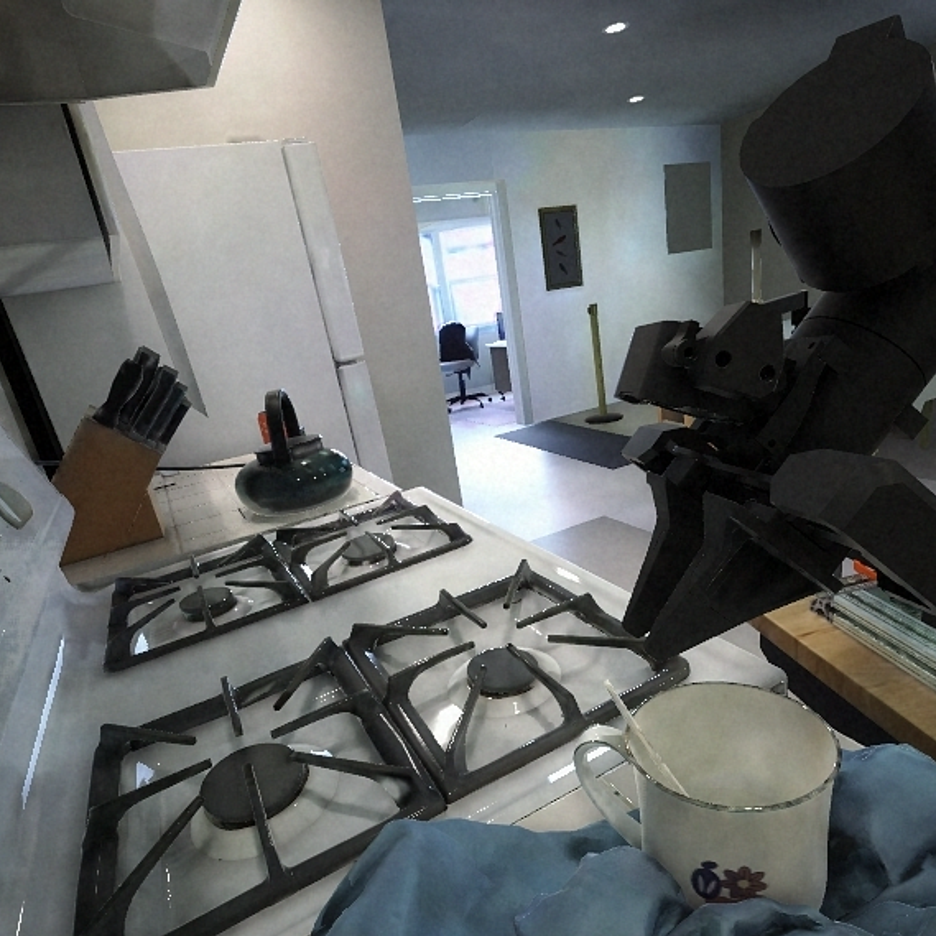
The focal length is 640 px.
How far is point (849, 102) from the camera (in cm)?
20.2
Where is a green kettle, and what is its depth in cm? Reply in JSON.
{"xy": [285, 494], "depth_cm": 105.8}
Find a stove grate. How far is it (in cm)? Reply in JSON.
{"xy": [413, 731], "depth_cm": 50.0}
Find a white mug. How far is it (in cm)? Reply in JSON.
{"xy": [767, 811], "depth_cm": 24.8}
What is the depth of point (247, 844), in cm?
45.7
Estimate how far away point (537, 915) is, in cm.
28.0
